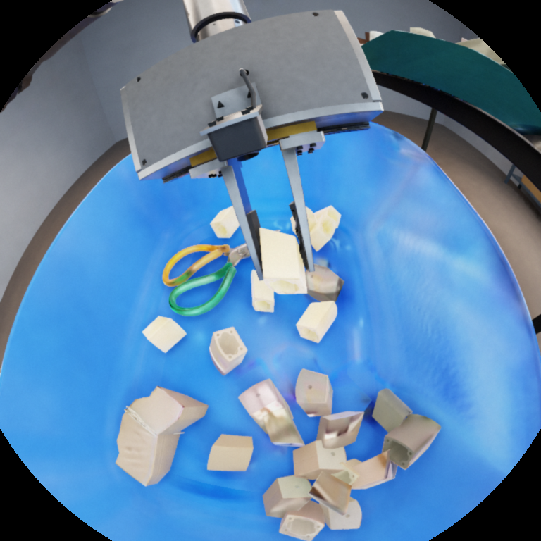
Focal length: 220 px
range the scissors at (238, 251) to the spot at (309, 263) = 18 centimeters.
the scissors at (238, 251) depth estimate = 31 centimeters.
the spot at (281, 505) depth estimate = 11 centimeters.
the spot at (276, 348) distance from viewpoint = 24 centimeters.
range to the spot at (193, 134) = 11 centimeters.
